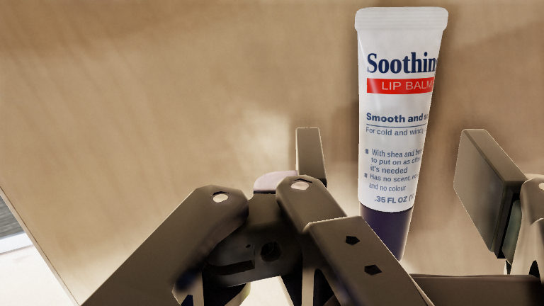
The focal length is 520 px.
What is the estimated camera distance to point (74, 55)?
16.8 cm

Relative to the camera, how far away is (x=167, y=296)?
0.289 feet

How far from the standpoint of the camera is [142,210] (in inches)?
7.57

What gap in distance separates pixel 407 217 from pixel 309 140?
4.4cm

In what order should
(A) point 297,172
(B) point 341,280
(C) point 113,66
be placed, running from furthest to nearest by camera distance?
1. (C) point 113,66
2. (A) point 297,172
3. (B) point 341,280

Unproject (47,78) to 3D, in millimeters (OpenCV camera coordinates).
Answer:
(-74, -25, 171)

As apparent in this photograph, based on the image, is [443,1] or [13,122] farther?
[13,122]

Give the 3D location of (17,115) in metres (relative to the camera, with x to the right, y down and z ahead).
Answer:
(-0.087, -0.013, 0.177)

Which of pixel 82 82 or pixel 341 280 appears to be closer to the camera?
pixel 341 280

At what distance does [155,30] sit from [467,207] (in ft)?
0.361

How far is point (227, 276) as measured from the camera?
0.122 meters

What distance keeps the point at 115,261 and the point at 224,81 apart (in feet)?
0.282

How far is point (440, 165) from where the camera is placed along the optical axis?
0.592ft

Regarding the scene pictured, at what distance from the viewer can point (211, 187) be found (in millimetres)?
123

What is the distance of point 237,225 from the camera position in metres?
0.116

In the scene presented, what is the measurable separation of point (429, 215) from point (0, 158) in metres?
0.155

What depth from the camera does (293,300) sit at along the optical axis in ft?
0.396

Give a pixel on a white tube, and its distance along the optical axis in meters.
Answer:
[382, 50], 0.157 meters
